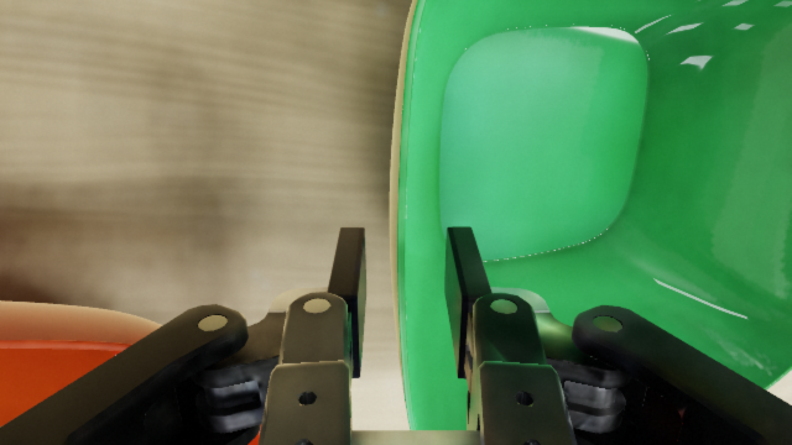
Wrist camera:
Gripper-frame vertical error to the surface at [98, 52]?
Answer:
Up 5 centimetres
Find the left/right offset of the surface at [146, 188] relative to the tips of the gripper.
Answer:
Left 9 centimetres
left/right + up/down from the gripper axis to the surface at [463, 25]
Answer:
Right 2 centimetres, up 6 centimetres
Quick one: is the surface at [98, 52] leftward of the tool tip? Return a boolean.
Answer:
True
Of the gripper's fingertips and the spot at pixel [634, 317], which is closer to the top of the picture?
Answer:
The gripper's fingertips
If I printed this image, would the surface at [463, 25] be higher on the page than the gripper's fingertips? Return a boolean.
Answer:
True
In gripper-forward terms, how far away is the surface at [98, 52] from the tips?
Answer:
Approx. 5 centimetres
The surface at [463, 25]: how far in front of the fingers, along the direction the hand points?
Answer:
Approx. 7 centimetres
